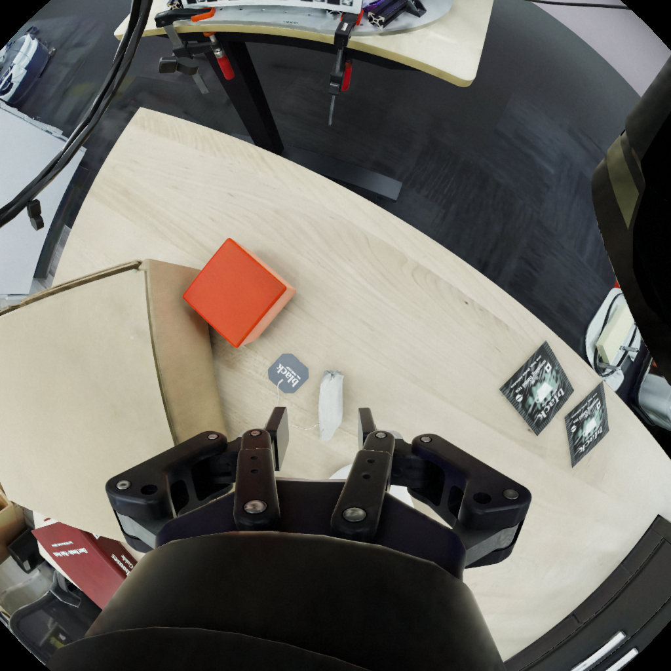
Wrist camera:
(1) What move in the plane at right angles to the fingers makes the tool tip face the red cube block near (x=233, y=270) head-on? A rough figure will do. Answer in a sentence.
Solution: Move 0.06 meters to the left and 0.09 meters up.
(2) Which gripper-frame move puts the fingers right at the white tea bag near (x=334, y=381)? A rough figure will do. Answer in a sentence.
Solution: 0.01 meters to the right, 0.01 meters up and 0.04 meters forward to get there.
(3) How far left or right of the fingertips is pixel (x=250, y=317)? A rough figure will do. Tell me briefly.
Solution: Estimate: 0.04 meters to the left.
